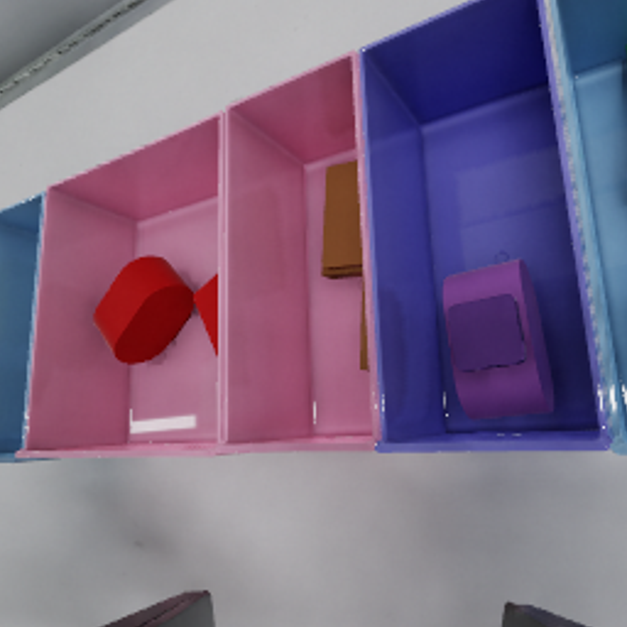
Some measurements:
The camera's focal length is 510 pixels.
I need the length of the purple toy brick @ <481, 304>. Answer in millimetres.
60 millimetres
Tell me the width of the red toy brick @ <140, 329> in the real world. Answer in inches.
2.4 inches
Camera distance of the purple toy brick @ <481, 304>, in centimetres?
19.7 centimetres
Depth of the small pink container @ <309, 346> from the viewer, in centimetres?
28.6 centimetres
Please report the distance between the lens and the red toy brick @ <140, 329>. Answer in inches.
12.3 inches
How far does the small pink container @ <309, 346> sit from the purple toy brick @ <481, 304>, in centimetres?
11.7 centimetres
